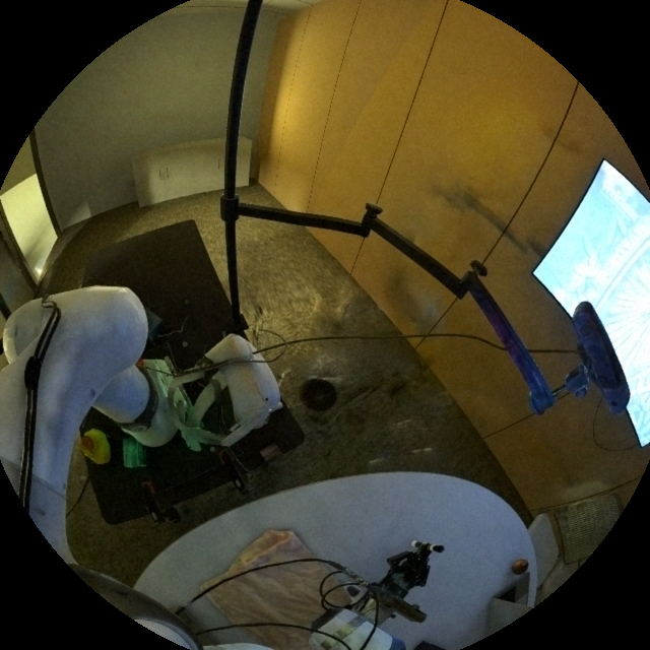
Distance between the stop button located at (x=96, y=452) and the white rounded casing located at (x=249, y=381) please Answer: It's about 0.467m.
Would the white rounded casing located at (x=249, y=381) be more than 0.6m from the camera in this shot? Answer yes or no. Answer: no
Along the viewing direction, how far away is the spot at pixel (x=569, y=437)? Answer: Somewhere near 0.795m.
Seen from the camera, which is farther off, the stop button located at (x=96, y=452) or the spot at pixel (x=475, y=448)? Answer: The more distant is the spot at pixel (x=475, y=448).
does the spot at pixel (x=309, y=446) exceed 0.53m in distance from the camera
Answer yes or no. Answer: yes
